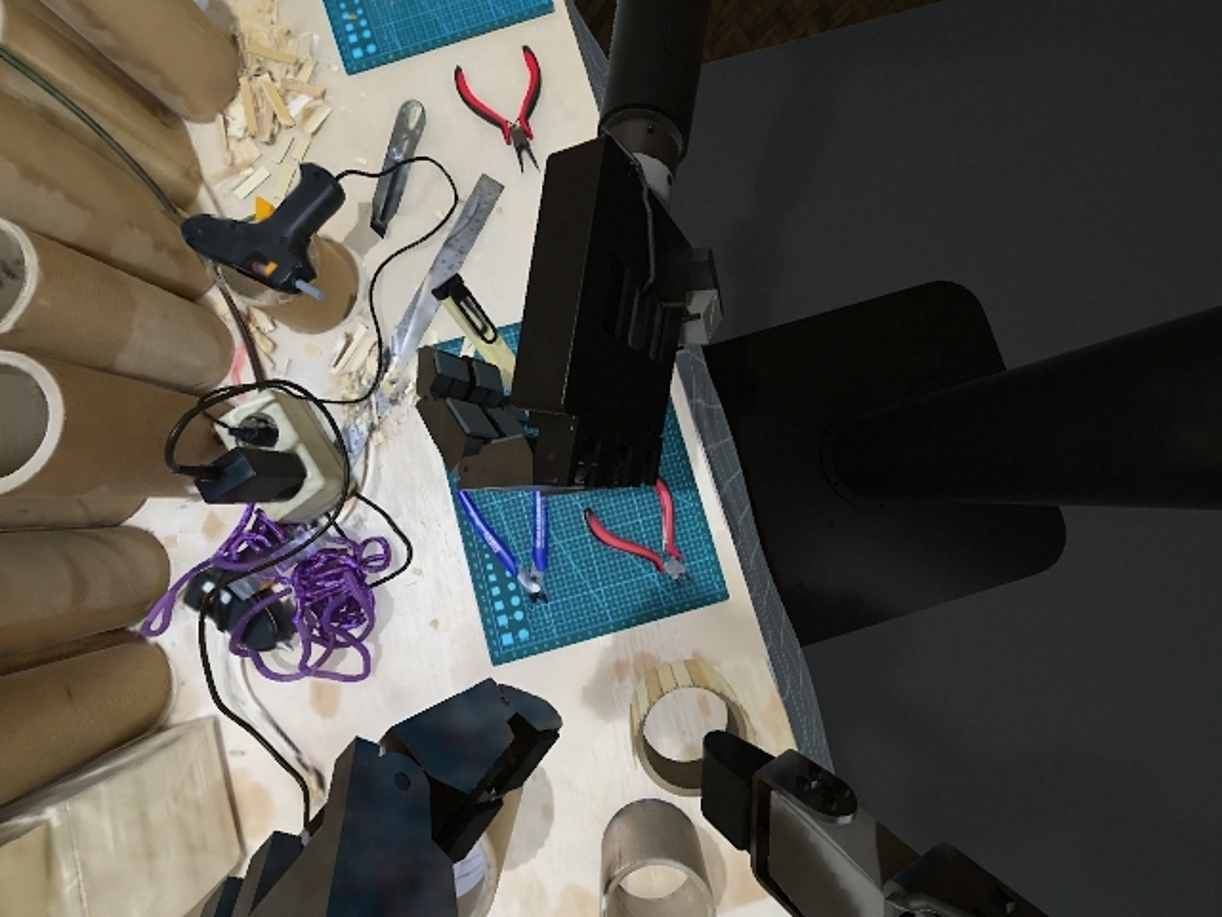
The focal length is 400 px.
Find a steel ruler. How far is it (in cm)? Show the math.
Pixel: (428, 302)
Opposite edges: (387, 372), (493, 179)
Size in pixels = √((493 − 387)² + (372 − 179)²) = 220 px
True size ≈ 21.8 cm
Distance from the camera = focal length × true size / size in pixels = 400 × 21.8 / 220 = 39.6 cm
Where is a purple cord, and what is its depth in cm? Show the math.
Pixel: (312, 593)
Opposite edges: (300, 550), (344, 630)
Size in pixels = √((344 − 300)² + (630 − 550)²) = 91 px
True size ≈ 7.6 cm
Distance from the camera = focal length × true size / size in pixels = 400 × 7.6 / 91 = 33.4 cm
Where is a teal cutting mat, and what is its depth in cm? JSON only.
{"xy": [604, 577], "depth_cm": 36.7}
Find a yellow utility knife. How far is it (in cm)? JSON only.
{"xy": [472, 321], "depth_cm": 27.5}
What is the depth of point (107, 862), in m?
0.27
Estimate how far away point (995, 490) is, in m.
0.45
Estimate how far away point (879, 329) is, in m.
0.75
